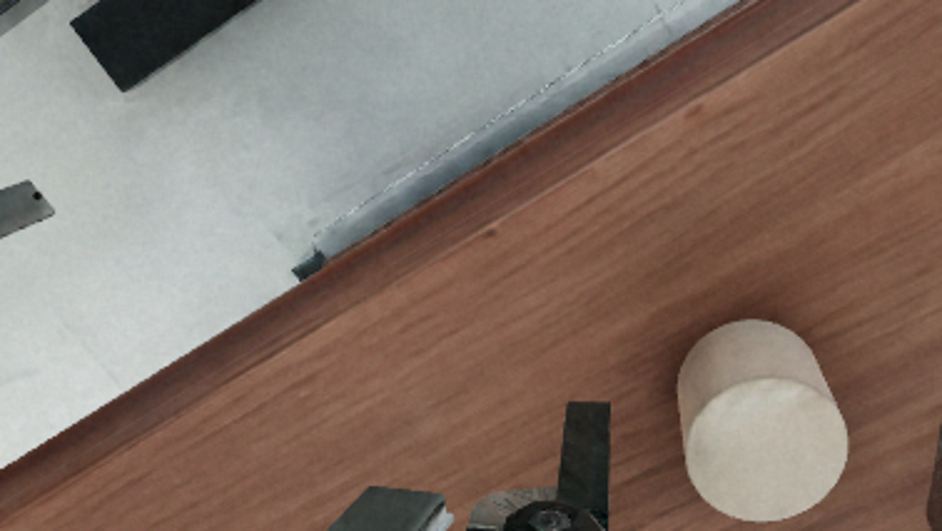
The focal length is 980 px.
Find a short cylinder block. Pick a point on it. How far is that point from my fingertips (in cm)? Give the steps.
Where the fingertips would meet: at (767, 447), depth: about 17.0 cm
Short cylinder block: at (766, 435), depth: about 17.0 cm
Ahead = object depth - fingertip depth = 17.0 - 17.0 = 0.0 cm
Right of the fingertips: about 0.0 cm
Down from the fingertips: about -0.2 cm
Distance = sqrt(ahead^2 + right^2 + down^2) = sqrt(0.0^2 + 0.0^2 + (-0.2)^2) = 0.2 cm
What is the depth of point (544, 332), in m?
0.195
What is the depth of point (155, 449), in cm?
20.7
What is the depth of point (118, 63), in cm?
85.8
